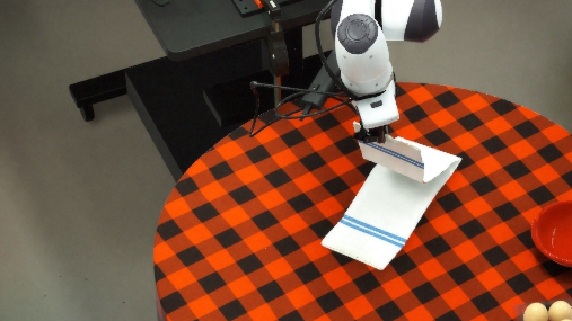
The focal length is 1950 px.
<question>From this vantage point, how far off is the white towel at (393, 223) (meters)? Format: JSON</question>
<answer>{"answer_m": 3.68}</answer>
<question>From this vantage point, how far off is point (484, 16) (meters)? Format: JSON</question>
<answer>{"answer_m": 5.28}</answer>
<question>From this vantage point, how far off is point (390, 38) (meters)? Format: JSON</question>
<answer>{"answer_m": 3.31}</answer>
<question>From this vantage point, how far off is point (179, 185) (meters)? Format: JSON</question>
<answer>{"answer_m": 3.78}</answer>
